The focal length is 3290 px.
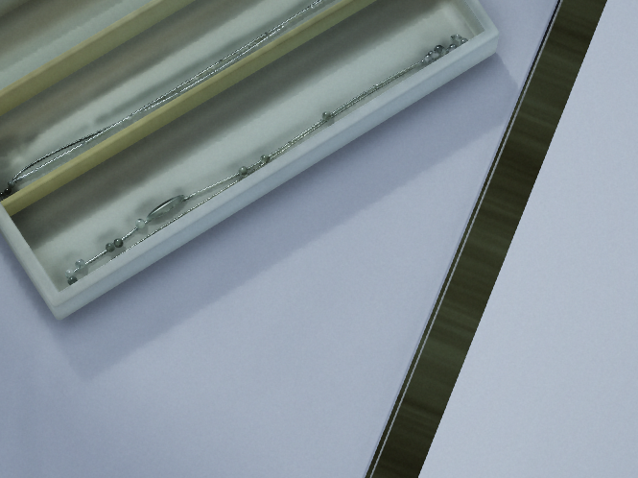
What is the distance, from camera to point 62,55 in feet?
4.624

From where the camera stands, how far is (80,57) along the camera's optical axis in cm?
141.6

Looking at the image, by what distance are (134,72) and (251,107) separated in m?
0.053

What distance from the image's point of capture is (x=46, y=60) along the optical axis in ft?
4.684

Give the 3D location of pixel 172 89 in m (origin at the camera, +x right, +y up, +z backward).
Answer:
(-0.063, 0.065, -1.426)

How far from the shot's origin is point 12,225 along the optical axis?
1.383 meters

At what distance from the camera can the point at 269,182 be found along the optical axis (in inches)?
55.19

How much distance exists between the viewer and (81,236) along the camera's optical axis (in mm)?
1406

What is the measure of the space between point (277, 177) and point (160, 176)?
0.052 meters

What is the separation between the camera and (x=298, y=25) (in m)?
1.436

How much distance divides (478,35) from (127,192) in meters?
0.165

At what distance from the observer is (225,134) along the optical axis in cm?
142.1

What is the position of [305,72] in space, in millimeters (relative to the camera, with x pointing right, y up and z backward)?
(-6, 72, -1430)

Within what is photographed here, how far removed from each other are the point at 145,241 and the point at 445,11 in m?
0.173
